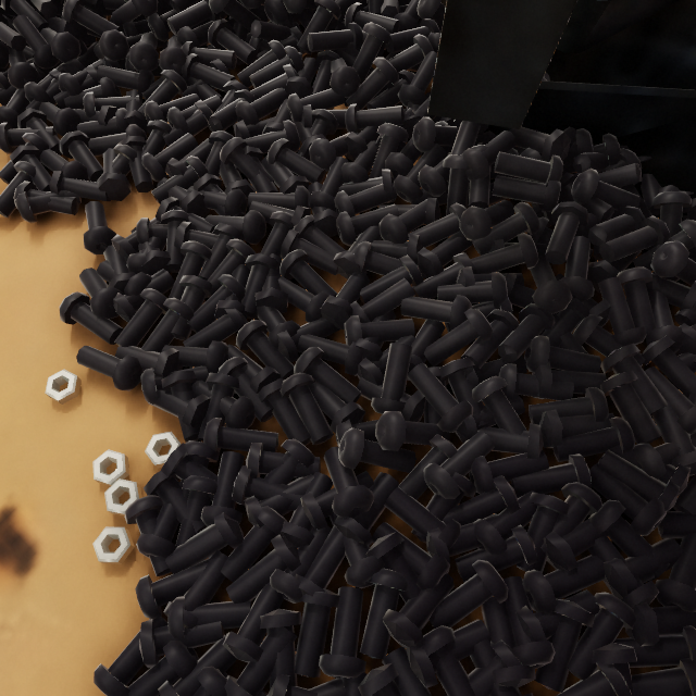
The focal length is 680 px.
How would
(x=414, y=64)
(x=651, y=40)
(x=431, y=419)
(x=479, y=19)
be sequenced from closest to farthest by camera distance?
(x=479, y=19) < (x=431, y=419) < (x=651, y=40) < (x=414, y=64)

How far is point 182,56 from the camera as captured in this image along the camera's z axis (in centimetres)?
19.1

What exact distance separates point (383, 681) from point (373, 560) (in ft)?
0.07

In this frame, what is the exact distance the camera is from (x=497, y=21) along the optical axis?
119 mm

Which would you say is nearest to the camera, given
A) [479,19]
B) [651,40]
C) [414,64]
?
[479,19]

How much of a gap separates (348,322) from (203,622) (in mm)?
67

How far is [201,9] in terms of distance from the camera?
197 millimetres

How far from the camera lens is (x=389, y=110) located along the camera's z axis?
0.18m

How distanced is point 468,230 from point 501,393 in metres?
0.04

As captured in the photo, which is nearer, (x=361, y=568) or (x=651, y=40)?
(x=361, y=568)

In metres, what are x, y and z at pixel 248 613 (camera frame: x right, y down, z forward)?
(-0.019, 0.050, 0.129)

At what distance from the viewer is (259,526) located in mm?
134

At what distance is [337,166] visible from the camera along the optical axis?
0.17 m

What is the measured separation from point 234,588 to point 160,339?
0.193ft

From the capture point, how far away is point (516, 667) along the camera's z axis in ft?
0.39

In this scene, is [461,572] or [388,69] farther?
[388,69]

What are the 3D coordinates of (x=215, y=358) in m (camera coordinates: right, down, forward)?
(-0.029, 0.002, 0.151)

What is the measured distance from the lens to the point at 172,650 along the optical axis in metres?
0.12

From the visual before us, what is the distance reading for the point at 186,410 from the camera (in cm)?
14.5

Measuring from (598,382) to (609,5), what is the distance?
8.6cm

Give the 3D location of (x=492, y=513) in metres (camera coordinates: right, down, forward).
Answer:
(0.028, 0.032, 0.134)

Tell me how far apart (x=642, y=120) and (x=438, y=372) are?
0.266ft

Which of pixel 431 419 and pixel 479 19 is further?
pixel 431 419
